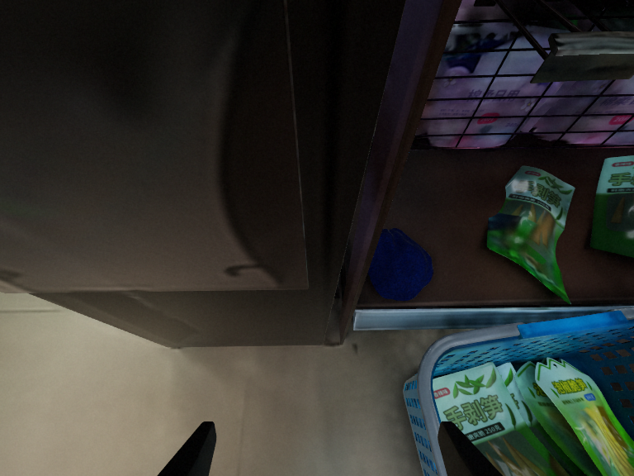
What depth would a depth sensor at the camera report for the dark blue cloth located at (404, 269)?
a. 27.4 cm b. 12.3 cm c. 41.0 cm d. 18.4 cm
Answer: c. 41.0 cm
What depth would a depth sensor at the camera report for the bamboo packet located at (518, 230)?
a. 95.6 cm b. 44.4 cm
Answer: b. 44.4 cm
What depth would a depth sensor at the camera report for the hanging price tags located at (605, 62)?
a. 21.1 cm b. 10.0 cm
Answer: a. 21.1 cm
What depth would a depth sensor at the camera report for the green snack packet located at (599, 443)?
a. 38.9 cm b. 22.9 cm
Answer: a. 38.9 cm
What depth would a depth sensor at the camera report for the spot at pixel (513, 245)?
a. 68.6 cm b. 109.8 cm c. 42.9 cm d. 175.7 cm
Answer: c. 42.9 cm
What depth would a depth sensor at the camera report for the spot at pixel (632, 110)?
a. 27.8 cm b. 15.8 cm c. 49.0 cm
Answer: c. 49.0 cm
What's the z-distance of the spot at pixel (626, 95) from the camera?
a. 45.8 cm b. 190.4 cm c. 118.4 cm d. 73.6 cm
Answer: a. 45.8 cm
